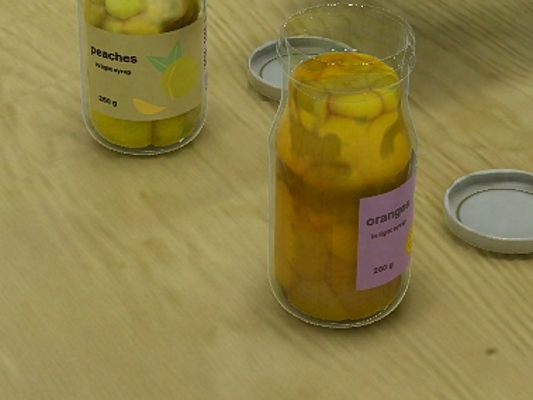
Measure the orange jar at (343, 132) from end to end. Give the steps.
Real span ~ 13.4 cm
Endpoints: (343, 2), (343, 328)
Span in the image = 328 - 2 = 326 px
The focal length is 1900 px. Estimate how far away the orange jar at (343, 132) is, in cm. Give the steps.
Depth = focal length * real span / span in the image = 1900 * 13.4 / 326 = 78.1 cm
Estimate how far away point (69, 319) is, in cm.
79.2
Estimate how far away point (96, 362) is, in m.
0.767
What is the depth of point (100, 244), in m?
0.840
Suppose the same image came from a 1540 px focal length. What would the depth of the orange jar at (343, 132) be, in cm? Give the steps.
Depth = focal length * real span / span in the image = 1540 * 13.4 / 326 = 63.3 cm
